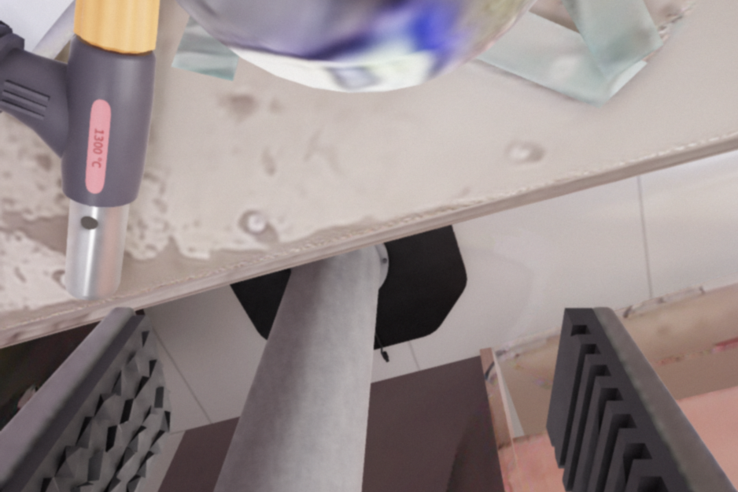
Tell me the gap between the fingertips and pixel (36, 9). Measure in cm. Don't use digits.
Twenty centimetres.
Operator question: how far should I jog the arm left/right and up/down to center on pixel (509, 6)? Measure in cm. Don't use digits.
Two centimetres to the right, five centimetres up.
